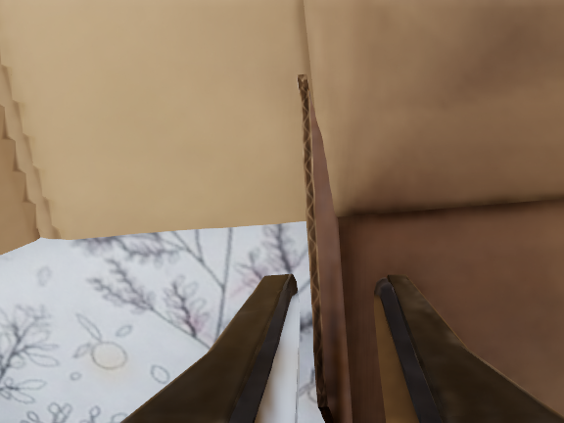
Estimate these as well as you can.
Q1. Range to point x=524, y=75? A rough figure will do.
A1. 18 centimetres

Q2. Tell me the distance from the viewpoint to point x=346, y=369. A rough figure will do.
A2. 17 centimetres

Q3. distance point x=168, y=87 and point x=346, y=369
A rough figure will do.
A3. 7 centimetres

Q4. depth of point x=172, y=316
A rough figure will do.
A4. 22 centimetres

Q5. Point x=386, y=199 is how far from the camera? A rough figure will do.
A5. 19 centimetres

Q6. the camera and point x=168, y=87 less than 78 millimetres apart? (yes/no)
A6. No

